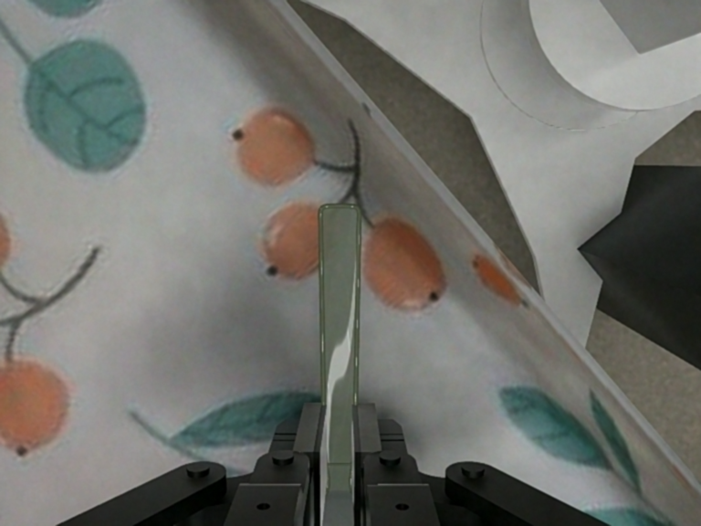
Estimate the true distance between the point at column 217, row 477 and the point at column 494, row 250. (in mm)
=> 113 mm
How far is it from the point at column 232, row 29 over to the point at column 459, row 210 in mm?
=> Roughly 86 mm.
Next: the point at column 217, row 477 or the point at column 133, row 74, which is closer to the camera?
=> The point at column 217, row 477, by the look of it.
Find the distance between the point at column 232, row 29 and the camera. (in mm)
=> Maybe 191 mm.
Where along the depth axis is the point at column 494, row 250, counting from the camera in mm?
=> Approximately 216 mm.
